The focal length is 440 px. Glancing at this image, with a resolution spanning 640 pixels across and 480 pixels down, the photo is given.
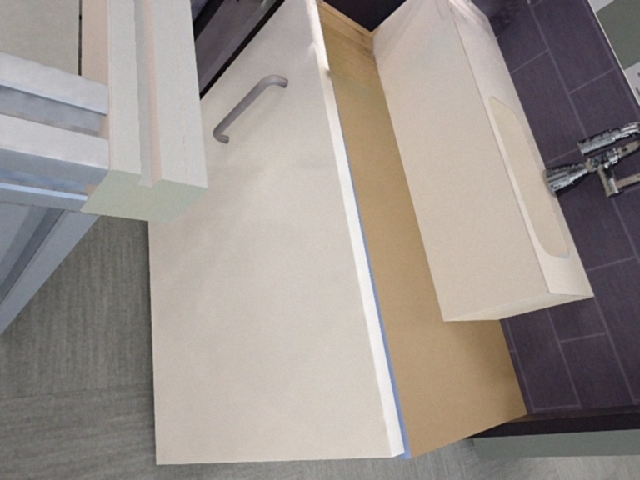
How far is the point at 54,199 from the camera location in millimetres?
173

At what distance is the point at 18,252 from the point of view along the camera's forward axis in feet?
0.800

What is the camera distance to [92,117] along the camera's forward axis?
0.567 feet

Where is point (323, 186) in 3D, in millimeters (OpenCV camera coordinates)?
(3, -49, 395)

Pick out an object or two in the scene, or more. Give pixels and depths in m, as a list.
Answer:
- white cabinet [292,306]: 0.407 m

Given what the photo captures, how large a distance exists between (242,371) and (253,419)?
4.9 centimetres

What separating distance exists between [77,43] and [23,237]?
10.3cm

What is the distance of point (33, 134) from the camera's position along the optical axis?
147mm

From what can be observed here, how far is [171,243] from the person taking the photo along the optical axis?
0.622m

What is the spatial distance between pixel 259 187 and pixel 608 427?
384 millimetres

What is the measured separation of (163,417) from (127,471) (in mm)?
87

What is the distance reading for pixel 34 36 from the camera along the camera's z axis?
20.2 cm

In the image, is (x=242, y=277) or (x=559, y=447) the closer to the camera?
(x=242, y=277)

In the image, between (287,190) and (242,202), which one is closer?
(287,190)

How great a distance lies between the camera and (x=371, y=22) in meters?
0.514

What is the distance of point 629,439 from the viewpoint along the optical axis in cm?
82.4

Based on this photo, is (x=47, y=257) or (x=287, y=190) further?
(x=287, y=190)

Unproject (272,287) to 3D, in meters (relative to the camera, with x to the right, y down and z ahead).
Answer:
(-0.048, 0.048, 0.434)
